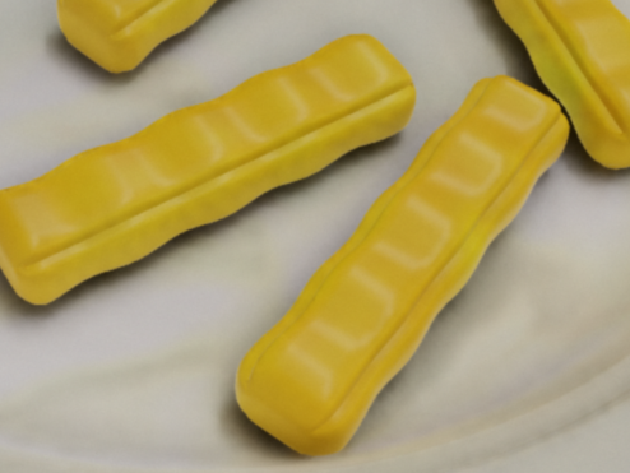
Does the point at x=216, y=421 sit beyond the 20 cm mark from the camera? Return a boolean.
false

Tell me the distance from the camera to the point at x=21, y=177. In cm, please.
14.7

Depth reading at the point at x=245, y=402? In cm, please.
12.7

